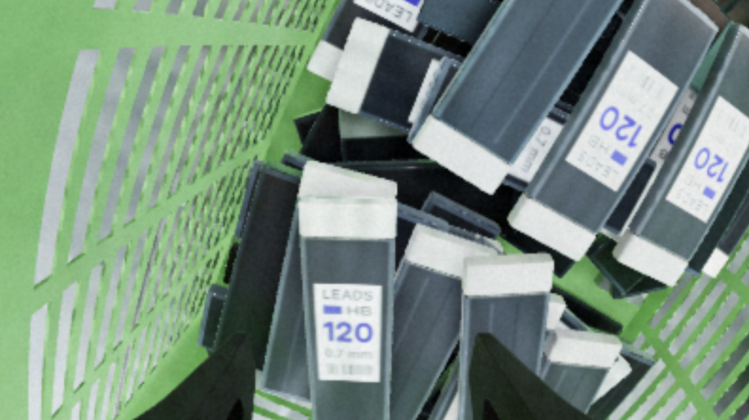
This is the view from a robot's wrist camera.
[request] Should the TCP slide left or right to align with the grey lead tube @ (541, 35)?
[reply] right
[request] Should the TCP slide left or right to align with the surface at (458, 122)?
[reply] right
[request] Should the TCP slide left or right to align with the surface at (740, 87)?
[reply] right
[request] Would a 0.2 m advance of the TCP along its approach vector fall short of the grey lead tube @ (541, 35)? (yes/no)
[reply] no
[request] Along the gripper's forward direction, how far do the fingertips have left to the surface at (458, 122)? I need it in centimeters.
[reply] 7.1 cm from the fingertips.
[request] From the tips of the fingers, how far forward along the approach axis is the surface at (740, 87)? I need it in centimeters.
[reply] Close to 6.8 cm.
